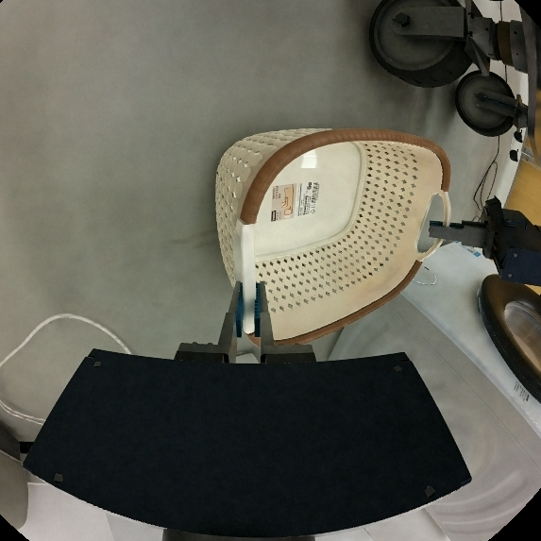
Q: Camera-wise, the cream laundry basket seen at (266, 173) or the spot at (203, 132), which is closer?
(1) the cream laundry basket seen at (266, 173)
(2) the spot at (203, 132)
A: (1)
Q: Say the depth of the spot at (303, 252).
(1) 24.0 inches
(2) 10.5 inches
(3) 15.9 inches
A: (3)
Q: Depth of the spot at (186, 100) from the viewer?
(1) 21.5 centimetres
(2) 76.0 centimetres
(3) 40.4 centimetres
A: (1)
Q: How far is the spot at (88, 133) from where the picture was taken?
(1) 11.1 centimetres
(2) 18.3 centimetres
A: (2)
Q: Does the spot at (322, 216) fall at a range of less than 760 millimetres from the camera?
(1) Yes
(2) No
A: (1)
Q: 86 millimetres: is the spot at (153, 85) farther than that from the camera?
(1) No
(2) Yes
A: (2)
